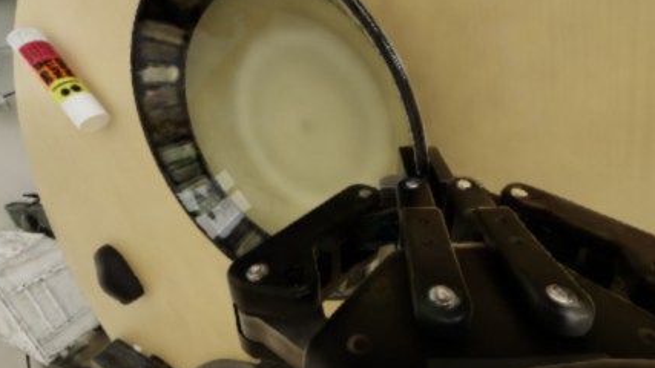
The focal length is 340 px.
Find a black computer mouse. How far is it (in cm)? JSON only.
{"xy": [111, 281], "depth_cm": 47.5}
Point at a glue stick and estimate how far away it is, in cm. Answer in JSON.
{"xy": [62, 75], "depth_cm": 33.9}
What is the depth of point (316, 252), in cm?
9.8
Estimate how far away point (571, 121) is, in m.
0.16
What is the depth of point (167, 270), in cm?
43.9
